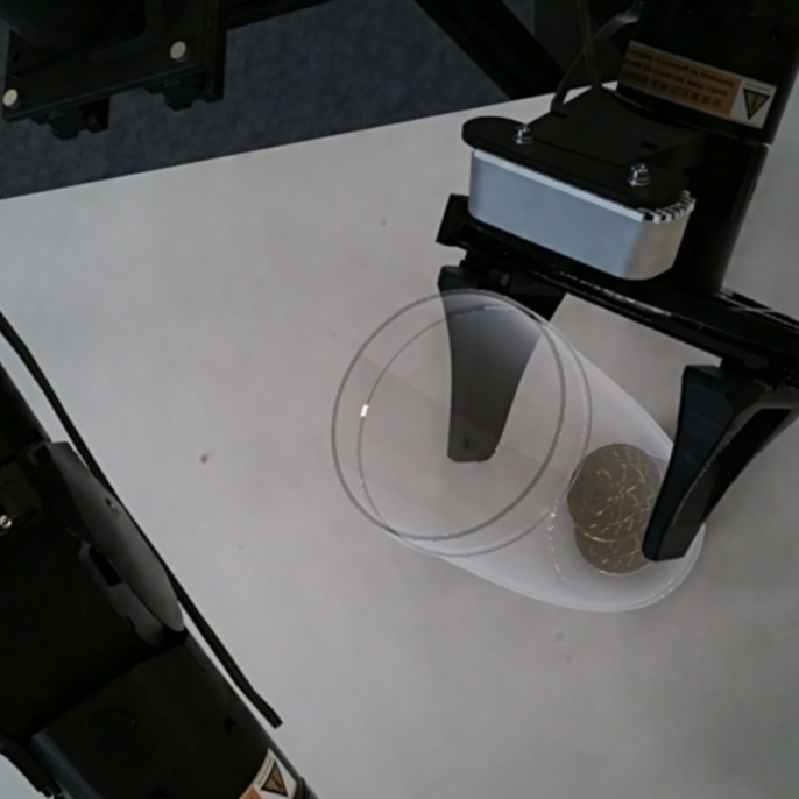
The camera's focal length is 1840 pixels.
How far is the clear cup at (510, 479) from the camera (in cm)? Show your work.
Physical span: about 8.0 cm
Endpoints: (454, 564), (589, 362)
Span in pixels = sqrt((589 - 454)^2 + (564 - 362)^2) = 243 px
Depth = focal length * physical span / span in pixels = 1840 * 8.0 / 243 = 60.6 cm
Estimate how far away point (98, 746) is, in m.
0.50
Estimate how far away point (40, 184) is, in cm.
198.3
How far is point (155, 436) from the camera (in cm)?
85.4
